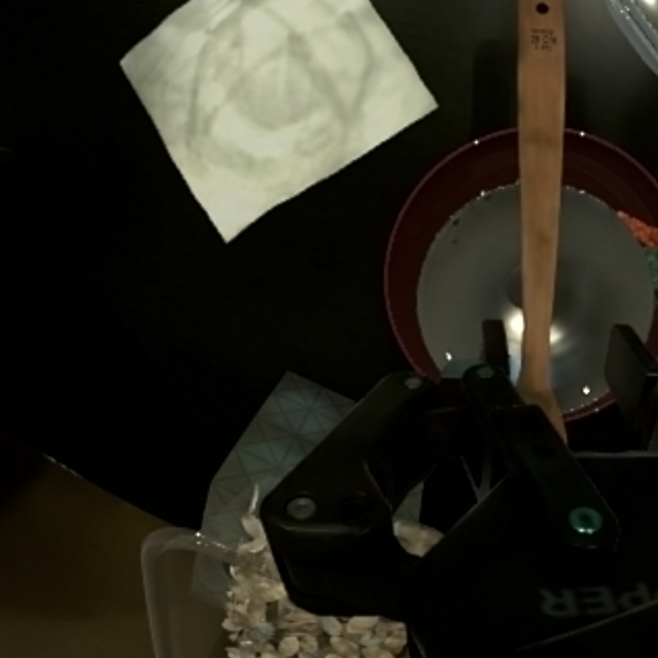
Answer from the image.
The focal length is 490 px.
<question>What's the camera's distance to the wooden spoon located at (536, 9)? Answer in millimetres. Answer in JSON.</question>
<answer>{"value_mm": 182}</answer>
<question>Of the spot at (522, 638) and the spot at (364, 15), which lies nearer to the camera? Answer in JSON.</question>
<answer>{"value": "spot at (522, 638)"}</answer>
<question>From the camera, how far is the white napkin located at (291, 44)? Answer in millimetres. Answer in JSON.</question>
<answer>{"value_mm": 270}</answer>
<question>Which is more close to camera, the spot at (84, 148) or the spot at (524, 364)? Answer in JSON.</question>
<answer>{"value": "spot at (524, 364)"}</answer>
<question>Which sits closer to the camera, the spot at (426, 268) or the spot at (567, 503), in this frame? Answer in JSON.</question>
<answer>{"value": "spot at (567, 503)"}</answer>
<question>From this vantage point, how far off is the spot at (470, 15)? Answer in millimetres. Answer in JSON.</question>
<answer>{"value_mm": 239}</answer>
